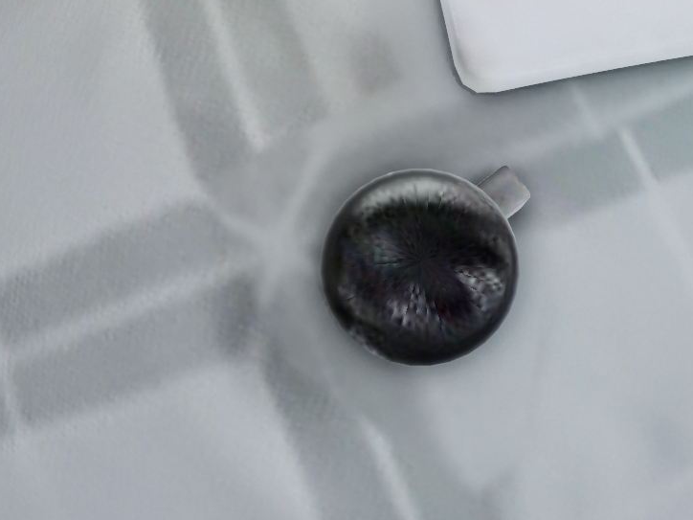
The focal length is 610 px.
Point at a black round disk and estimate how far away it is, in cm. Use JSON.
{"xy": [385, 250], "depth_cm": 18.2}
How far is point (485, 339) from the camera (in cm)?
18.1
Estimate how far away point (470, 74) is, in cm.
20.5
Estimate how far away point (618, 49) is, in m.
0.203
